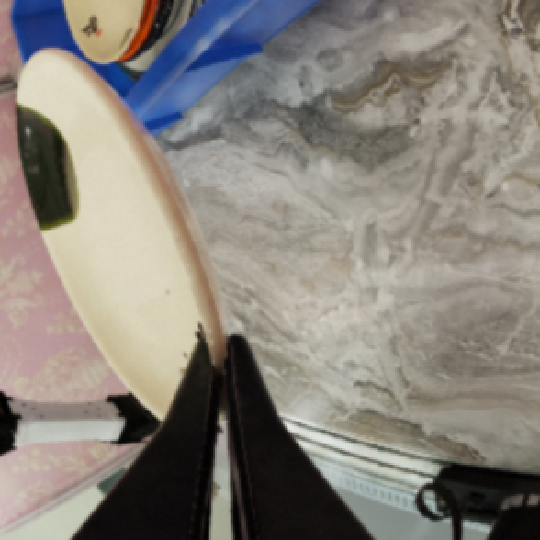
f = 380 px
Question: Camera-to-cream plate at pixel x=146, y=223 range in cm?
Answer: 11.3cm

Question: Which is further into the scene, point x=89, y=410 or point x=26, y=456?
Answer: point x=26, y=456

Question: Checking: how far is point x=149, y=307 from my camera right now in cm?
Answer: 14.3cm

